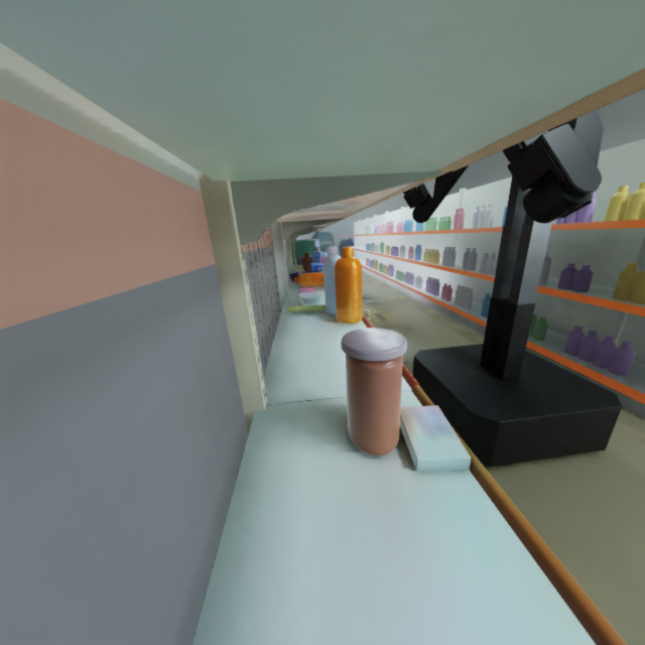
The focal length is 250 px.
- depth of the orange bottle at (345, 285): 30 inches
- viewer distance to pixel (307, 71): 5 inches
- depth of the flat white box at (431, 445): 12 inches
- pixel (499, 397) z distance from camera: 40 inches
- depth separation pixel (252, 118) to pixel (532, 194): 18 inches
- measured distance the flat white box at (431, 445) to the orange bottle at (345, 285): 21 inches
